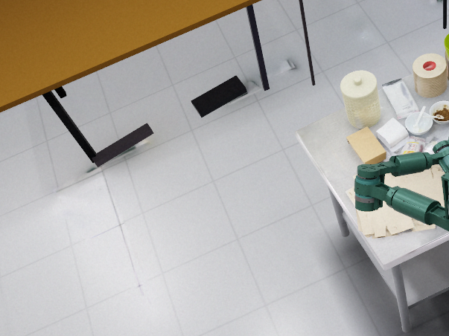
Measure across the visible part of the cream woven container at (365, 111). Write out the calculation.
Real size ≈ 13.0 cm
Edges: (346, 113), (380, 105)
Size in pixels = √((380 − 346)² + (113 − 105)²) = 35 px
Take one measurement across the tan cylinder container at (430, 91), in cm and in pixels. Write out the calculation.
Real size ≈ 12.2 cm
Edges: (414, 84), (446, 81)
Size in pixels = √((446 − 414)² + (84 − 81)²) = 32 px
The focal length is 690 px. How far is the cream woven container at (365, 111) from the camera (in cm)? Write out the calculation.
Depth = focal length × real size / size in pixels = 690 × 13.0 / 35 = 256.3 cm
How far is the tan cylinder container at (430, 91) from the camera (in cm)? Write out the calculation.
Depth = focal length × real size / size in pixels = 690 × 12.2 / 32 = 263.1 cm
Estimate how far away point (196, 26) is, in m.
3.21
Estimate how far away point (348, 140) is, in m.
2.57
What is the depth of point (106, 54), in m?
3.21
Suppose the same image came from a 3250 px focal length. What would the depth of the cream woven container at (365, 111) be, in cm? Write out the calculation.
Depth = focal length × real size / size in pixels = 3250 × 13.0 / 35 = 1207.1 cm
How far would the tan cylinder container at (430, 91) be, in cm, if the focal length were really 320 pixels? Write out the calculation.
Depth = focal length × real size / size in pixels = 320 × 12.2 / 32 = 122.0 cm
